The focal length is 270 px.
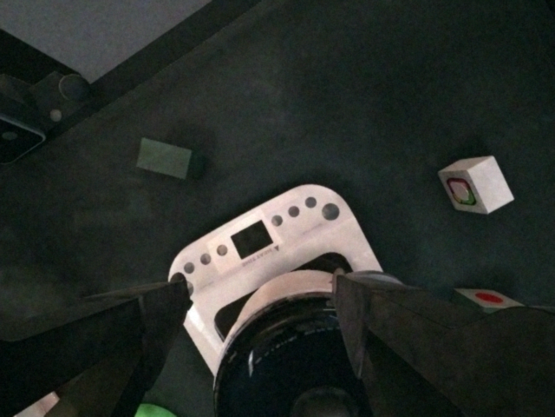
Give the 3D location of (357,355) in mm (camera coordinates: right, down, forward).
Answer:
(20, 37, 69)

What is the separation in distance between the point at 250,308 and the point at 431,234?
0.573ft

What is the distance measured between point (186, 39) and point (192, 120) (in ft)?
0.211

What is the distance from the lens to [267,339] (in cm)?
13.2

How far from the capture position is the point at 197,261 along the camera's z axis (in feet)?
0.688

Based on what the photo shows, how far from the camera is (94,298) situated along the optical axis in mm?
63

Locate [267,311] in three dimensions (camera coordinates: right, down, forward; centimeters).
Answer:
(-0.5, 5.3, 14.0)

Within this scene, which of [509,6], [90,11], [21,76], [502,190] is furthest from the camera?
[90,11]

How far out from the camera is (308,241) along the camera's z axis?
0.202m

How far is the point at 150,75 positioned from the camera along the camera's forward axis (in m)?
0.223

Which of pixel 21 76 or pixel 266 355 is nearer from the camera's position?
pixel 266 355

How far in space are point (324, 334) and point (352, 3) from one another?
0.245 m

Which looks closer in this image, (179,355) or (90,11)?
(179,355)

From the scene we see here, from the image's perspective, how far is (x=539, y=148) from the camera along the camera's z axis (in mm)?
230

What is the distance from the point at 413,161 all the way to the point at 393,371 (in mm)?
206

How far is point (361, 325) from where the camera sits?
0.221ft

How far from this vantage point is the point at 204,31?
220 millimetres
